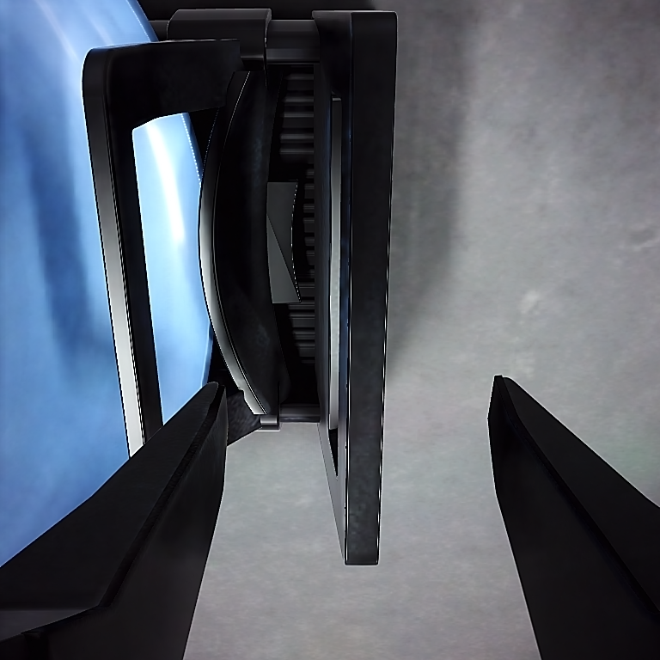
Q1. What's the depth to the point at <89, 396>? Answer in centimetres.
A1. 20.8 centimetres

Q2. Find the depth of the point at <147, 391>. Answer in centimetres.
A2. 16.1 centimetres

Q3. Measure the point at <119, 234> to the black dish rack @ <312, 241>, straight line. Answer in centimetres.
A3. 8.3 centimetres

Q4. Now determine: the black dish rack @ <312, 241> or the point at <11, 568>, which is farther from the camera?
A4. The black dish rack @ <312, 241>

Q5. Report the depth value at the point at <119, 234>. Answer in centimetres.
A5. 14.3 centimetres

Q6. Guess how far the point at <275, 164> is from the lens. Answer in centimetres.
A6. 20.9 centimetres

